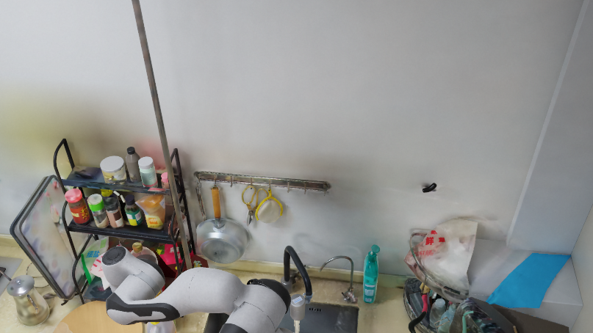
Quick check: how far is the metal pole at [160, 127] from the aluminium saucepan at [223, 235]? Just about 0.56 metres.
I'm trying to tell which is farther from the camera, the seasoning jar at [117, 214] or the metal pole at [160, 127]. I'd go with the seasoning jar.
how far away is the blue cloth at [530, 286] from the camera in this shot I'd estimate 1.98 metres.
Who is nearer to the camera, the aluminium saucepan at [223, 235] or the spot at [591, 259]? The spot at [591, 259] is closer.
What distance is the steel hook rail at [234, 179] from the camera at? About 2.12 metres from the camera.
